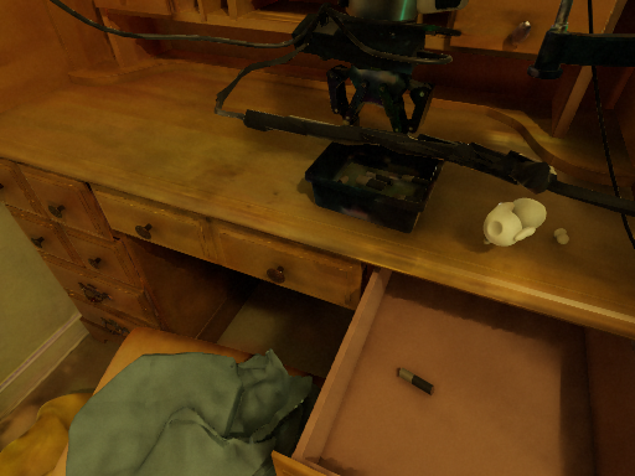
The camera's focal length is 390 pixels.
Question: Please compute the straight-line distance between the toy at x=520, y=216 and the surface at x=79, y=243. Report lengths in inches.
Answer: 34.8 inches

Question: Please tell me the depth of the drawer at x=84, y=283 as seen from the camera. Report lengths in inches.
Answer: 40.1 inches

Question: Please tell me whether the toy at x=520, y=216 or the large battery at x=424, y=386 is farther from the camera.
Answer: the large battery

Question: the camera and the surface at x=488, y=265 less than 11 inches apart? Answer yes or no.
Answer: no

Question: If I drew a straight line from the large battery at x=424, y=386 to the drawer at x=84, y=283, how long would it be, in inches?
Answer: 35.5 inches

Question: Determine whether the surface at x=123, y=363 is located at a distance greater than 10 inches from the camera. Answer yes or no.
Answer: yes

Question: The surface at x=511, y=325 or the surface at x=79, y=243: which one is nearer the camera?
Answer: the surface at x=511, y=325

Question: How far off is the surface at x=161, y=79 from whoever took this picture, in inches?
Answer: 38.0 inches

